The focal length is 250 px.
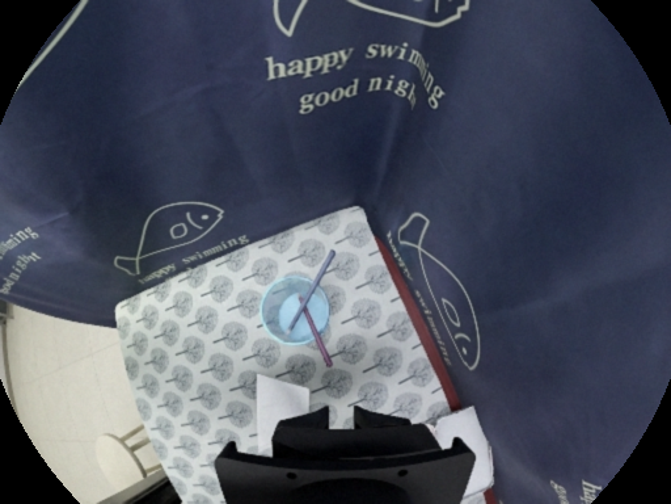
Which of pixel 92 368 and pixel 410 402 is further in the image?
pixel 92 368

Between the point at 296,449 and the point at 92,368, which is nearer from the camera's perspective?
the point at 296,449

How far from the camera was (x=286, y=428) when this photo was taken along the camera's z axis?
0.089 metres

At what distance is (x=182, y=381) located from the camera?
0.346 m

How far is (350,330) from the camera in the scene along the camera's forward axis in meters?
0.386

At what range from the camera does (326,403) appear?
1.128ft

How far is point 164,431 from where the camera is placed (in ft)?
1.001

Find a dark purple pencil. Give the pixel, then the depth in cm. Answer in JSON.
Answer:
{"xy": [324, 349], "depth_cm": 25.2}

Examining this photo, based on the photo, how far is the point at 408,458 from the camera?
0.066 m

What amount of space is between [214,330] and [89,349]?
5.446ft

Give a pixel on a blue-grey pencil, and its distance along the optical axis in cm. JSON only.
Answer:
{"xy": [326, 265], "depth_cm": 28.4}

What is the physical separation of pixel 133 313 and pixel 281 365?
1.122ft

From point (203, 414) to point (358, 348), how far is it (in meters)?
0.304

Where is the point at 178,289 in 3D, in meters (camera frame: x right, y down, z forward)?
(-0.301, 0.072, 0.406)

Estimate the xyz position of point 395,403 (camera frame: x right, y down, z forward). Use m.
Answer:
(0.097, 0.247, 0.342)

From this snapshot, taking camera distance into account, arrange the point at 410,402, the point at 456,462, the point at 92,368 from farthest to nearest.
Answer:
the point at 92,368
the point at 410,402
the point at 456,462

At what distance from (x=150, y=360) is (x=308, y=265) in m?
0.374

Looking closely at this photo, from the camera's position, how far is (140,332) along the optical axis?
14.65 inches

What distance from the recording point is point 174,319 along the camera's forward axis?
385mm
